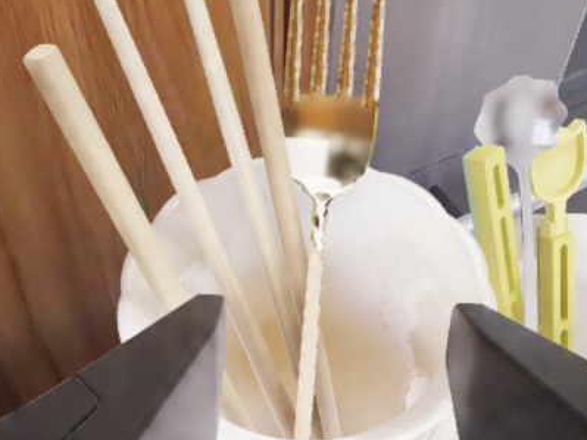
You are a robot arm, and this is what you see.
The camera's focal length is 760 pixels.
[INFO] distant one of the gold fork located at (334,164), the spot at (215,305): the gold fork located at (334,164)
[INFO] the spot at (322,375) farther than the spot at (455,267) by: 0.04 m
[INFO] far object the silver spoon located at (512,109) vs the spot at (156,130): the silver spoon located at (512,109)
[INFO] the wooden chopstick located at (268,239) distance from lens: 0.22 m
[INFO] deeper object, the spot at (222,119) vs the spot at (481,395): the spot at (222,119)
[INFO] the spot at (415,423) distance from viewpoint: 0.17 m
